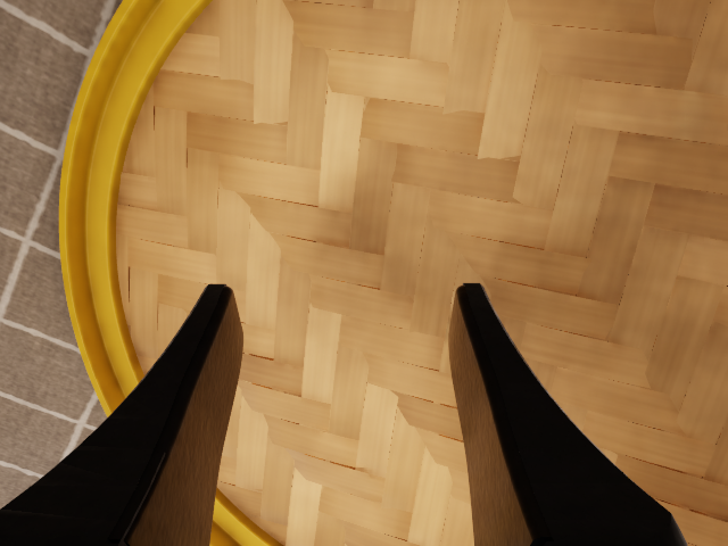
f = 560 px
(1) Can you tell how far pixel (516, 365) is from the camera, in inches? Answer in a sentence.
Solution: In camera coordinates, pixel (516, 365) has a depth of 4.5 in.
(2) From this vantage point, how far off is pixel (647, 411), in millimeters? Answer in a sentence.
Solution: Pixel (647, 411) lies at roughly 168 mm from the camera.
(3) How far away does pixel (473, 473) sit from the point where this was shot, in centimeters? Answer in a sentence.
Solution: The range from the camera to pixel (473, 473) is 12.4 cm.
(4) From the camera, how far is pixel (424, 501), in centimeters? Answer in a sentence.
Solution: The depth of pixel (424, 501) is 20.1 cm.
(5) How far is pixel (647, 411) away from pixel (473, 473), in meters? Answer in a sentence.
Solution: Pixel (647, 411) and pixel (473, 473) are 0.074 m apart.
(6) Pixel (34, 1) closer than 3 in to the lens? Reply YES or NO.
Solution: NO
